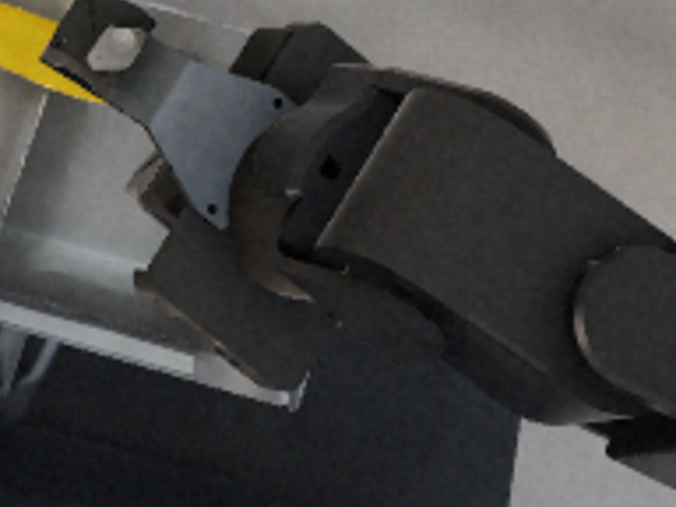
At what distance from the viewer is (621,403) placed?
4.661ft

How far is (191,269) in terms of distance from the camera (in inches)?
58.51

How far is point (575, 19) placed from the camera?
165.2 cm

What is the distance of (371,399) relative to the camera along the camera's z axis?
1759 millimetres

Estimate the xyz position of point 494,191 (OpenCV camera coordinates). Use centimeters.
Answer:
(4.6, -1.8, 141.3)

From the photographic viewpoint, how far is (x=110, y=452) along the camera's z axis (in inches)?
68.84

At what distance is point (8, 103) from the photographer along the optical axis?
1.627 meters

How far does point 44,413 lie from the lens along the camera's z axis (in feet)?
5.755

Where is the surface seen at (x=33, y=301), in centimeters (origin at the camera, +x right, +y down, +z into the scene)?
(-10.3, 1.6, 162.2)

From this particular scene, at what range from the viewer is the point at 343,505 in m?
1.745

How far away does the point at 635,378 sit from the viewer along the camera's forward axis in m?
1.410
